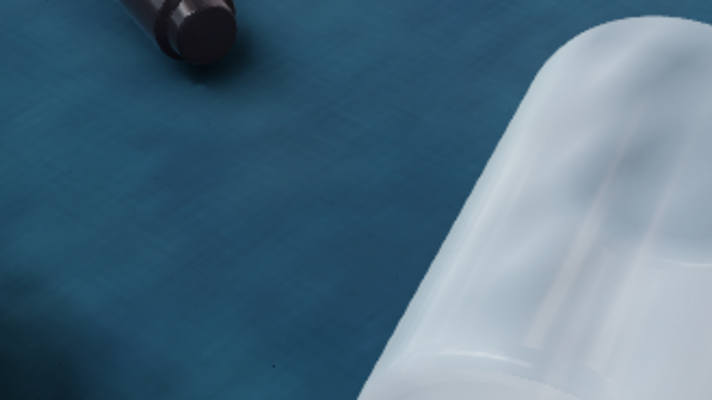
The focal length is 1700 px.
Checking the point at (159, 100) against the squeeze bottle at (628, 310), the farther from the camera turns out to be the point at (159, 100).
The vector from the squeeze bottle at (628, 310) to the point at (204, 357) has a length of 0.090 metres.
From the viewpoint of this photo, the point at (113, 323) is 0.283 metres away.
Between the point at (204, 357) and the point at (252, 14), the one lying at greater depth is the point at (252, 14).
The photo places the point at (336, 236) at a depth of 0.296 metres.
